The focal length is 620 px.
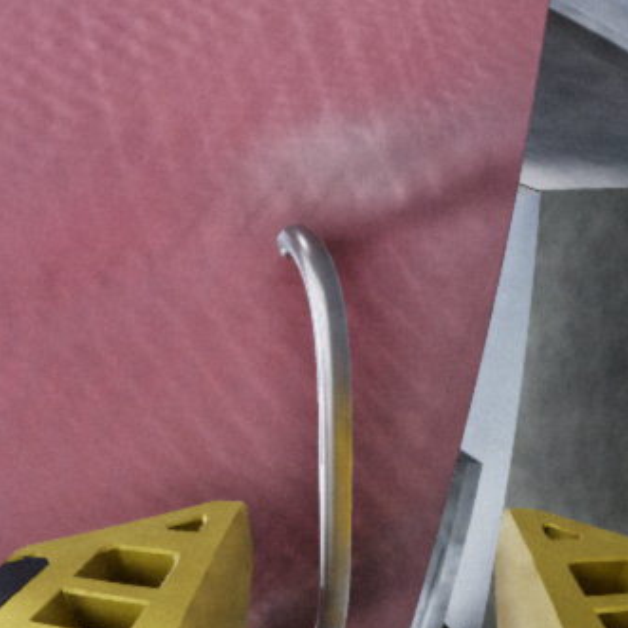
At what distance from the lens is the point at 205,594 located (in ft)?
0.22

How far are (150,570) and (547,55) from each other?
460 millimetres

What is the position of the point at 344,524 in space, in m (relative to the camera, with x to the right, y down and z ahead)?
(0.004, 0.032, 0.090)

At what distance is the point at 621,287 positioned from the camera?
0.74 meters

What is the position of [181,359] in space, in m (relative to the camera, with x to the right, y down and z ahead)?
(-0.022, 0.008, 0.103)

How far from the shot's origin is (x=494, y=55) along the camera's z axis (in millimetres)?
113

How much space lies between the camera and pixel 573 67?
1.402ft

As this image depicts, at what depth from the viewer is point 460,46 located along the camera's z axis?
110mm

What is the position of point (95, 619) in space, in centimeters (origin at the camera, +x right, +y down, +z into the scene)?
(-2.6, 3.5, 6.3)

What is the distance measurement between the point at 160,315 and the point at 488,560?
968 mm

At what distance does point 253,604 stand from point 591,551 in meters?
0.07

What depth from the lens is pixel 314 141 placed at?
0.10 m

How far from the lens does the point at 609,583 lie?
70 mm

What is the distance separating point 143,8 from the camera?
94mm

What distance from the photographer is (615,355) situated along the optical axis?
73.5 centimetres
